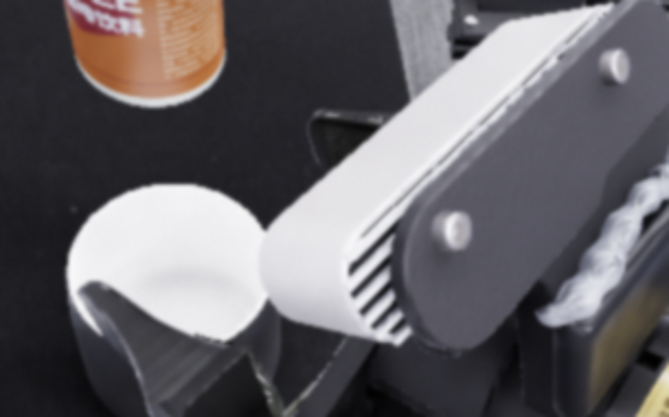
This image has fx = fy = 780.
What's the depth to the orange coffee bottle at <139, 12>?
289 mm
Please tell me the depth of the point at <88, 183> as seen from the camera.
458 mm
Which is nearer to the camera, would you say: the point at <577, 260> or the point at <352, 102>?
the point at <577, 260>
What's the distance from my viewpoint to the point at <196, 115>?
494 mm
Where along the depth axis is the point at <512, 69>, counting from the camera?
126 mm
Distance of the point at <62, 266> from the lens?
427 mm
Using depth, how far is the orange coffee bottle at <139, 12> from the point at <88, 183>?
190 mm
